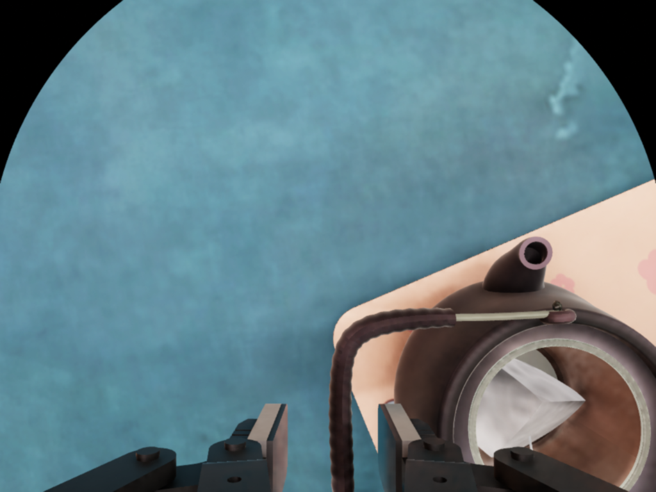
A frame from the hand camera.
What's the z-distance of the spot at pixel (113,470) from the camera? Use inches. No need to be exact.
4 in
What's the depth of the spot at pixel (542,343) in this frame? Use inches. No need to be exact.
6 in
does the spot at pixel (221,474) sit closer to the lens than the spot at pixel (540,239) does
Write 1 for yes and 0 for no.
1
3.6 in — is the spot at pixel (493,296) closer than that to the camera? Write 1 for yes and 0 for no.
0
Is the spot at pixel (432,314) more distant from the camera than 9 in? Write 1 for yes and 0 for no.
0
